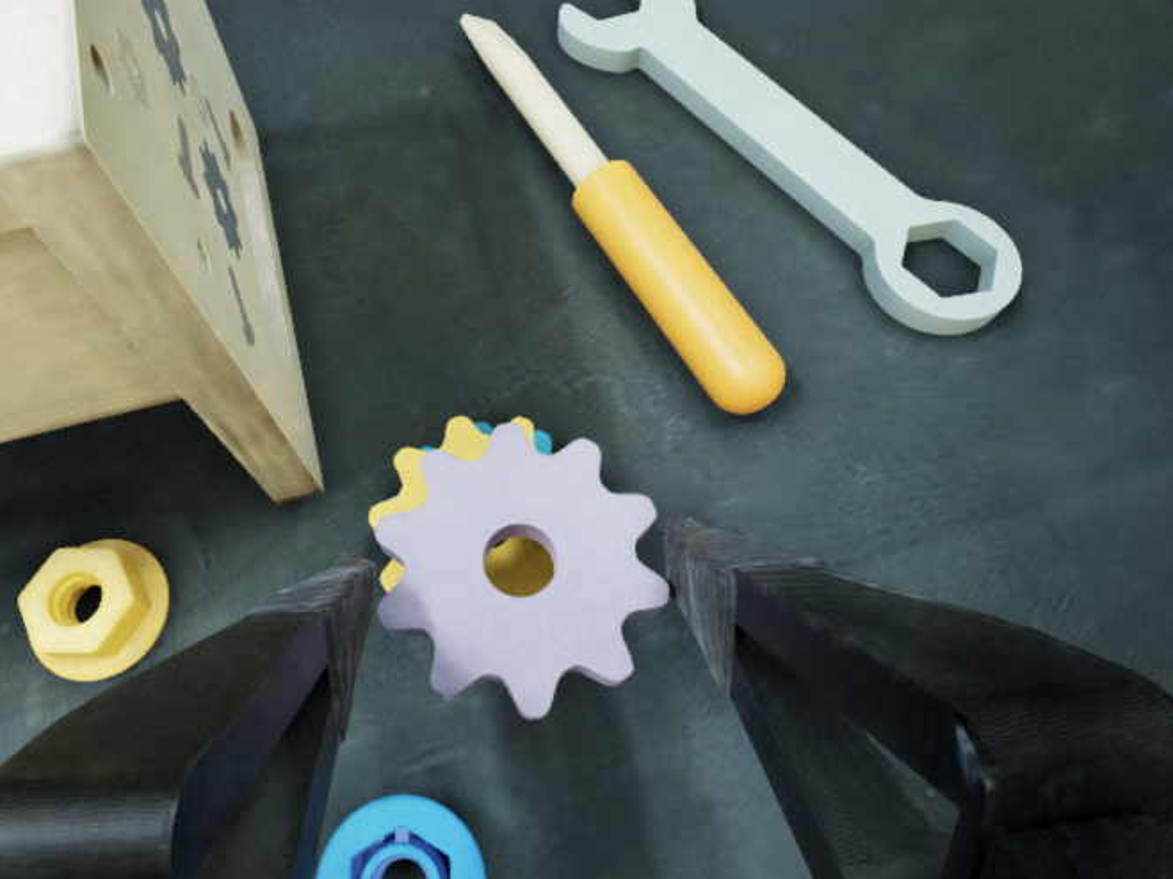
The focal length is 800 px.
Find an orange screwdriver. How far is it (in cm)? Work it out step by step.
Pixel: (709, 335)
Endpoints: (589, 229), (646, 186)
Span in pixels = √((646 − 589)² + (229 − 186)²) = 71 px
Actual span ≈ 1.9 cm
Distance = focal length × actual span / span in pixels = 800 × 1.9 / 71 = 21.4 cm
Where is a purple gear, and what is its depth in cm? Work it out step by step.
Pixel: (435, 552)
Endpoints: (519, 425), (525, 718)
Span in pixels = √((525 − 519)² + (718 − 425)²) = 293 px
Actual span ≈ 5.3 cm
Distance = focal length × actual span / span in pixels = 800 × 5.3 / 293 = 14.5 cm
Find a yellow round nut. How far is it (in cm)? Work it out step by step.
Pixel: (52, 641)
Endpoints: (78, 546), (118, 672)
Span in pixels = √((118 − 78)² + (672 − 546)²) = 132 px
Actual span ≈ 3.1 cm
Distance = focal length × actual span / span in pixels = 800 × 3.1 / 132 = 18.8 cm
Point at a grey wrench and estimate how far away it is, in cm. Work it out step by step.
Pixel: (826, 177)
Endpoints: (620, 16), (998, 312)
Span in pixels = √((998 − 620)² + (312 − 16)²) = 480 px
Actual span ≈ 14.3 cm
Distance = focal length × actual span / span in pixels = 800 × 14.3 / 480 = 23.8 cm
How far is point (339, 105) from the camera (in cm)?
25.8
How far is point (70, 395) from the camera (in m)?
0.14
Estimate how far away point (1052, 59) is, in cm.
25.5
